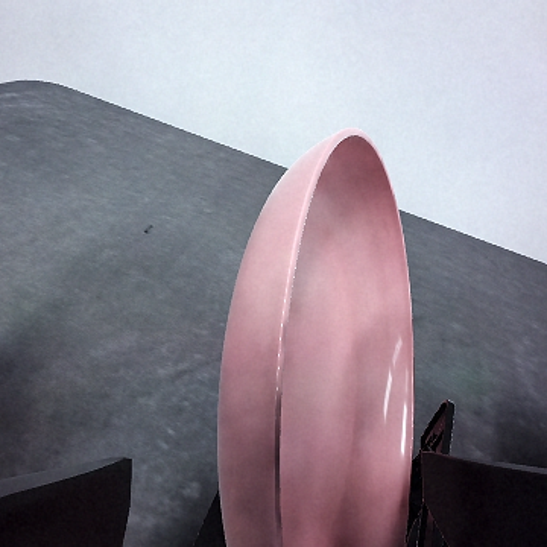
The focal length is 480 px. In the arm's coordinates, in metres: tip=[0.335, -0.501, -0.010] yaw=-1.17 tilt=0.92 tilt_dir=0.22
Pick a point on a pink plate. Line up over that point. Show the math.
Pink plate: at (295, 333)
Where the gripper would land: (260, 511)
Error right in the picture: about 0.025 m
Error up in the picture: about 0.080 m
Picture right, in the arm's axes = (cos(yaw), sin(yaw)) = (cos(-1.17), sin(-1.17)) = (0.390, -0.921)
Picture up, in the arm's axes = (-sin(yaw), cos(yaw)) = (0.921, 0.390)
Move = error right * picture right + error up * picture up = 0.025 * (0.390, -0.921) + 0.080 * (0.921, 0.390) = (0.083, 0.008) m
Target = tip + move = (0.335, -0.501) + (0.083, 0.008) = (0.418, -0.493) m
Length of the move = sqrt(0.083^2 + 0.008^2) = 0.083 m
Lined up before the move (within 0.02 m)? 0.083 >= 0.02, so no
